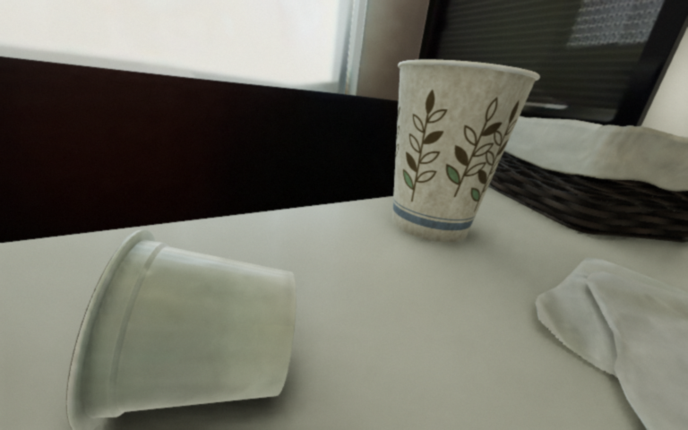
Need to know the nearer one: the paper cup at <470, 99> or the spot at pixel <538, 263>.
A. the paper cup at <470, 99>
B. the spot at pixel <538, 263>
A
How far into the scene is the spot at pixel <113, 128>, counting from the camera?
A. 246 cm
B. 119 cm
C. 58 cm
C
how far away is the spot at pixel <580, 383> from the camera in this shot
A. 26 cm
B. 11 cm
C. 17 cm
D. 40 cm
B
Taking depth into account, what's the distance between the spot at pixel <580, 383> and the spot at pixel <529, 374>? [centimetres]
2 cm.
